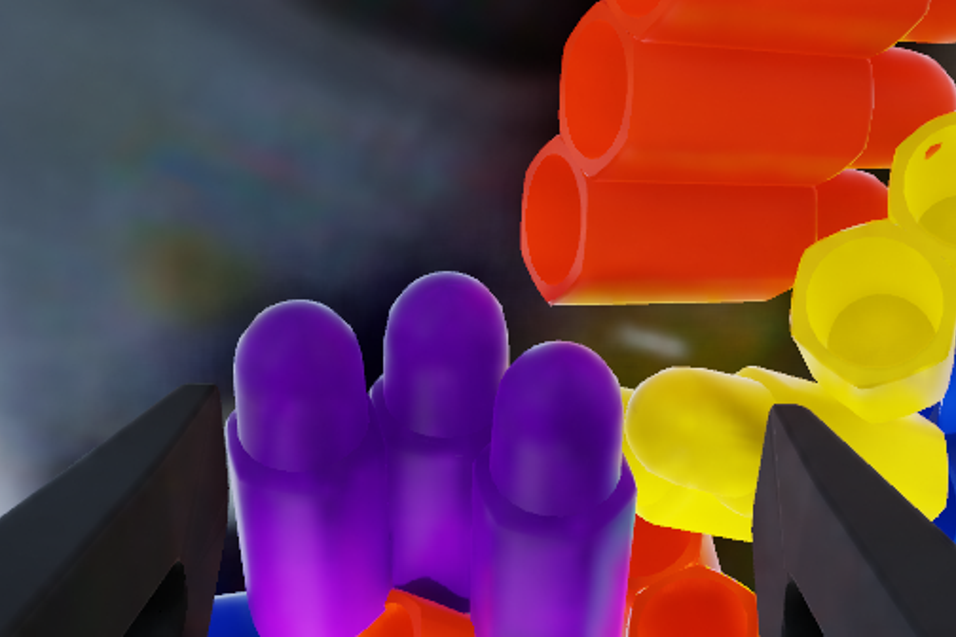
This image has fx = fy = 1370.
To touch the red-orange block seen at <778, 67>, the robot must shift its gripper 25 mm to the right, 28 mm up and 17 mm forward.
The arm's lateral step to align the jaws with pixel <368, 586> is 14 mm to the left.
The lateral shift required before the jaws line up with pixel <719, 82> is 19 mm to the right.
To be level with pixel <719, 82>, the gripper must still advance 14 mm.
The distance from the camera to pixel <368, 586> is 137 mm.
In the eye-in-hand camera, the up/down gap between the gripper's aim and pixel <719, 82> is 28 mm up.
